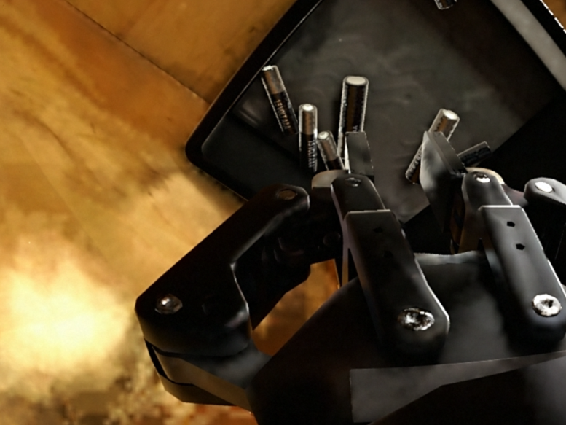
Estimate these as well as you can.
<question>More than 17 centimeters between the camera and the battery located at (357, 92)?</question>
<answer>Yes.</answer>
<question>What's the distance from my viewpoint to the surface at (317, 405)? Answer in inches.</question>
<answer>2.7 inches.</answer>
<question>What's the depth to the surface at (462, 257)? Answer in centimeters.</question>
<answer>9.8 centimeters.</answer>
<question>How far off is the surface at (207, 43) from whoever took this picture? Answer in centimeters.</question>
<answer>24.5 centimeters.</answer>
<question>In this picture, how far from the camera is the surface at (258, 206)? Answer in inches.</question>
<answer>4.7 inches.</answer>
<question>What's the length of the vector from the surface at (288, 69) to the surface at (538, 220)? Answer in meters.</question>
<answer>0.166 meters.</answer>
